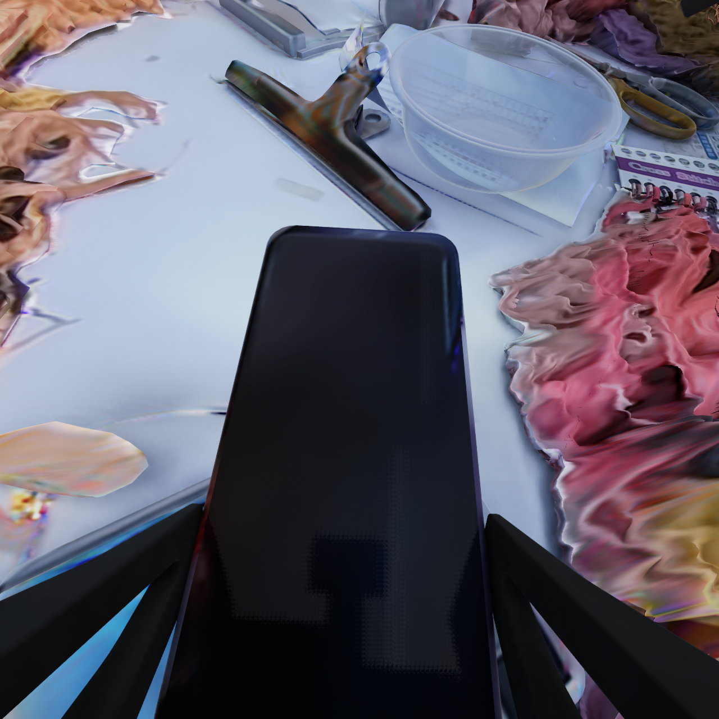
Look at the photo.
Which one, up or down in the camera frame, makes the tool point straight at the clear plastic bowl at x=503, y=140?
up
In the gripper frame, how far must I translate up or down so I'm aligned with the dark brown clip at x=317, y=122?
up 17.7 cm
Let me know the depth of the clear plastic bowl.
about 36.8 cm
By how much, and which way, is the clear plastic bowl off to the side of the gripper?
right 14.0 cm
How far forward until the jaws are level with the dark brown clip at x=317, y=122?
about 31.3 cm
